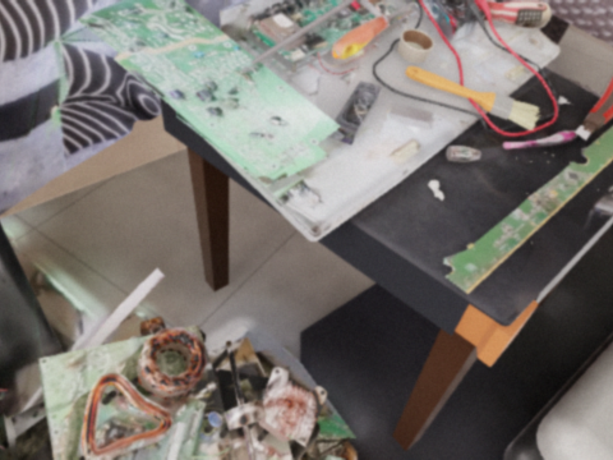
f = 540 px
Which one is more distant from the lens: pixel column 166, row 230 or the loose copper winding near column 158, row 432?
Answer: pixel column 166, row 230
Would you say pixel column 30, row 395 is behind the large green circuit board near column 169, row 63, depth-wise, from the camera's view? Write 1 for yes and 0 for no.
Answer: 1
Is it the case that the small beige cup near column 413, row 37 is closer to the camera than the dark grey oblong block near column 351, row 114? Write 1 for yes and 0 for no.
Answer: 0
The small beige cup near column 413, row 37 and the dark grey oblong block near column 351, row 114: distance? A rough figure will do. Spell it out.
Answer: twenty-one centimetres
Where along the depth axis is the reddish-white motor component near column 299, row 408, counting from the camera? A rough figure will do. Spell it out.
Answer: sixty-five centimetres
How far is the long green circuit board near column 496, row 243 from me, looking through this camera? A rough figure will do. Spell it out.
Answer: fifty-five centimetres
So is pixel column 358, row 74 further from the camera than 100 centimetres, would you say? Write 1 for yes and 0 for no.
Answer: 0
